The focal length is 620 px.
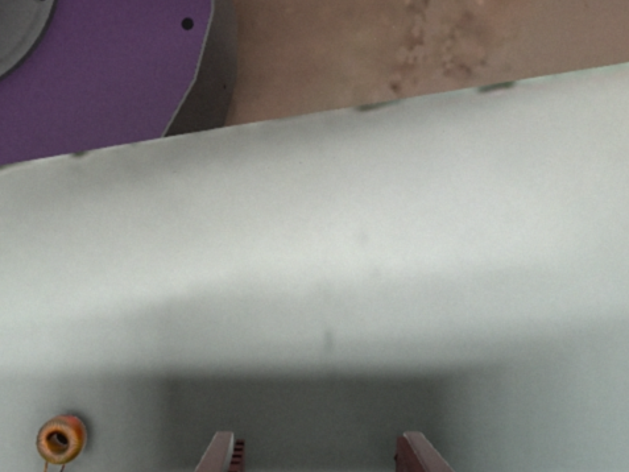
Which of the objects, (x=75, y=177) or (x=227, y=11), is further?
(x=227, y=11)

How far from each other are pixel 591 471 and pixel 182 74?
1.710 ft

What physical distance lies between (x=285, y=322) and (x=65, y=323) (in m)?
0.06

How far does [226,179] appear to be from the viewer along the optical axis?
0.589 ft

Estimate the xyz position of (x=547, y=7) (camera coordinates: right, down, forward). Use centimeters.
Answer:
(34.4, -33.8, 92.3)

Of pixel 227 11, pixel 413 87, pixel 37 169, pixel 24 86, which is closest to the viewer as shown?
pixel 37 169

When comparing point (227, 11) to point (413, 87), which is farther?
point (413, 87)

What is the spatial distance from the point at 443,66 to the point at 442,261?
31.29 inches

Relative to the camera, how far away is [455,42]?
3.014ft

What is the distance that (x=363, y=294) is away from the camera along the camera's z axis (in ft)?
0.59

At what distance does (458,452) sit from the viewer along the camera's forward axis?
7.17 inches

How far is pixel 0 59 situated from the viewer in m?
0.59

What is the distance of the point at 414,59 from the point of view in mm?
916

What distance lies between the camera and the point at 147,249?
0.587 ft

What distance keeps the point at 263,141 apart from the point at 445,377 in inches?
3.41

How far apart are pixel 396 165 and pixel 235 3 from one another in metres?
0.81

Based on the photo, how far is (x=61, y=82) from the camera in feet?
1.97

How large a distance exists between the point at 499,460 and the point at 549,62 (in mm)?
859

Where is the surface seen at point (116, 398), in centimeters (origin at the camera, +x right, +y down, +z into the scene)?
(-5.7, 4.7, 17.9)

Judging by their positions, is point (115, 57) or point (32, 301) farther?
point (115, 57)

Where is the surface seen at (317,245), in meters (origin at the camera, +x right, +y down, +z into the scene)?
(0.001, 0.003, 0.181)

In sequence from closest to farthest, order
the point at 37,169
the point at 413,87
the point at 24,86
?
1. the point at 37,169
2. the point at 24,86
3. the point at 413,87

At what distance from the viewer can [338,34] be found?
0.91 m
